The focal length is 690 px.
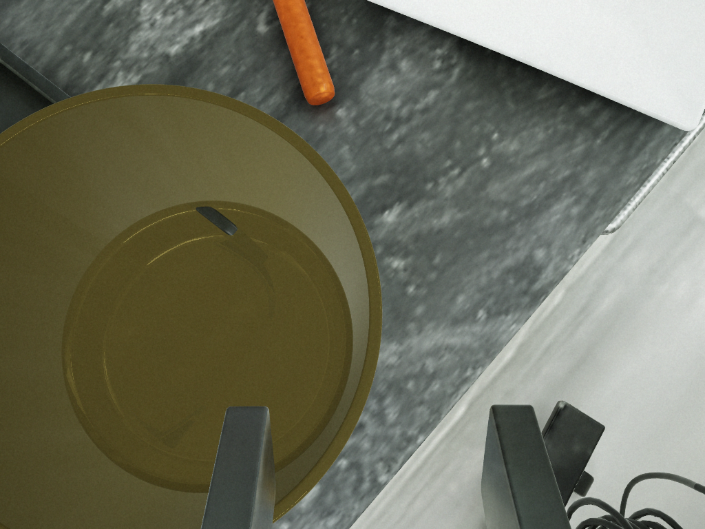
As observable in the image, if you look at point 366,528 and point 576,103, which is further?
point 366,528

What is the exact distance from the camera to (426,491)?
3.508 feet

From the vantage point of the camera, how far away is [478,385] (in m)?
1.101

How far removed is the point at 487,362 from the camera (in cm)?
25.1

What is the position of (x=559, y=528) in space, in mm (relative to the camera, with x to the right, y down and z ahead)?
(29, 36, 94)

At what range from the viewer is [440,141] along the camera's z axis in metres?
0.268

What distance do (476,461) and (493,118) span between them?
89.8cm

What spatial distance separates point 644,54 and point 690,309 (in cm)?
98.2

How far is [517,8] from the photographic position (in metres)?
0.264

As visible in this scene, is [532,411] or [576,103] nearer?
[532,411]

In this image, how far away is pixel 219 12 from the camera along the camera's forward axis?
27.9 cm

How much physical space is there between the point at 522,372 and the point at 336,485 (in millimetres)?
911

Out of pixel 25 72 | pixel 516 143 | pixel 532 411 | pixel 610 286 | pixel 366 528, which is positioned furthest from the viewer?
pixel 610 286

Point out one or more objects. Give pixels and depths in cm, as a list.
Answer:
- orange rod (310, 53): 26.2 cm

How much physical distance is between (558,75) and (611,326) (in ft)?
3.108

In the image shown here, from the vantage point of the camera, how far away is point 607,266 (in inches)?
44.82

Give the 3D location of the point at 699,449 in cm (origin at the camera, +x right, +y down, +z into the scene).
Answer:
(54.6, 29.1, 108.0)

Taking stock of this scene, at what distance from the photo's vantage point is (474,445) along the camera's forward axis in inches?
42.62
